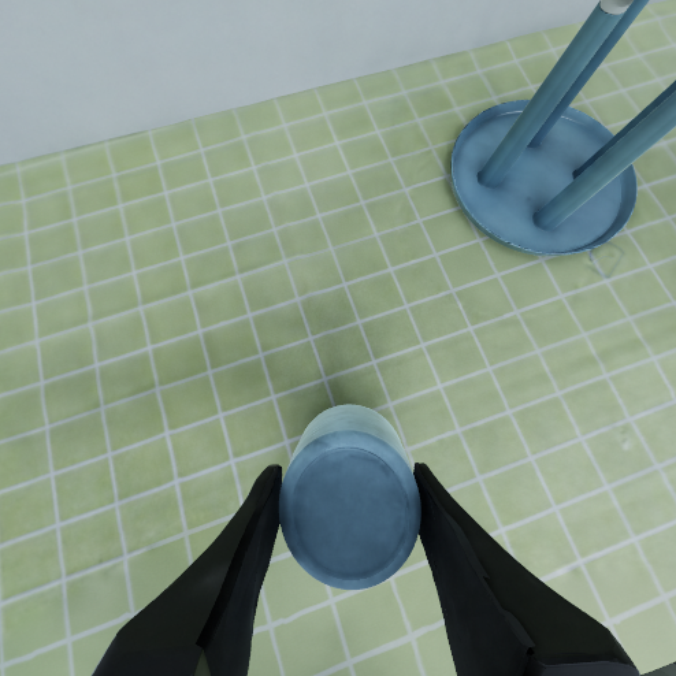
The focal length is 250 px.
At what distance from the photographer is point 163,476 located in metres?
0.21

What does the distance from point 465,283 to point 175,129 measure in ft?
1.16

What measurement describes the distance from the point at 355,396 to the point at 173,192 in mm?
281

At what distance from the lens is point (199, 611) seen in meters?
0.06

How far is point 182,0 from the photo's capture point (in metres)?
0.21

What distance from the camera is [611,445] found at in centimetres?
21.1

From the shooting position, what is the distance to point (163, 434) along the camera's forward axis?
0.22 metres

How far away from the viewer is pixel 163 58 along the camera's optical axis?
0.787 feet

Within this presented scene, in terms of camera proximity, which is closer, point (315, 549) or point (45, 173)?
point (315, 549)

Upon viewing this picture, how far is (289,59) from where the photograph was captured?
0.27 m

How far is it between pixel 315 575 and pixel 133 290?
277 mm

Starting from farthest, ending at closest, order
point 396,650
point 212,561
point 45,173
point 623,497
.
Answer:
point 45,173, point 623,497, point 396,650, point 212,561

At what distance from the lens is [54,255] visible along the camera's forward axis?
0.25m

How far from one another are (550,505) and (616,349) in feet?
0.49

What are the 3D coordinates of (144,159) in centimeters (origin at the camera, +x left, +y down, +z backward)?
(20.9, -19.2, -27.7)

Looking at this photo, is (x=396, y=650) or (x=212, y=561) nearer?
(x=212, y=561)

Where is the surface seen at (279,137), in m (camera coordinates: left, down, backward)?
(0.064, -0.220, -0.282)
